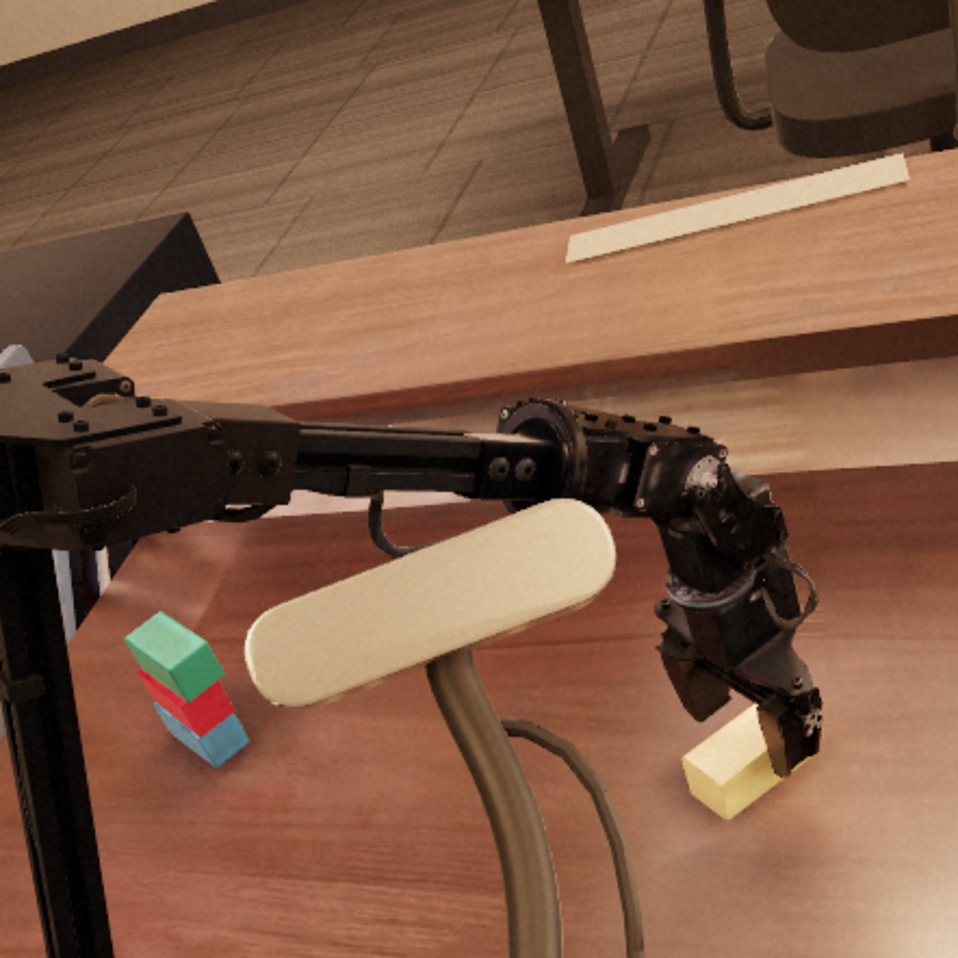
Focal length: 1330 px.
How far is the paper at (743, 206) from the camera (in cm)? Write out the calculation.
Physical size: about 21.5 cm
Opposite edges: (568, 251), (905, 166)
Apparent size = sqrt((905 - 568)^2 + (251 - 166)^2) = 348 px
Depth = focal length * physical size / apparent size = 1330 * 21.5 / 348 = 82.2 cm
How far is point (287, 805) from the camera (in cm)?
78.7
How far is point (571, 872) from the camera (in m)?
0.677
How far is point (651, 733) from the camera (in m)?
0.729
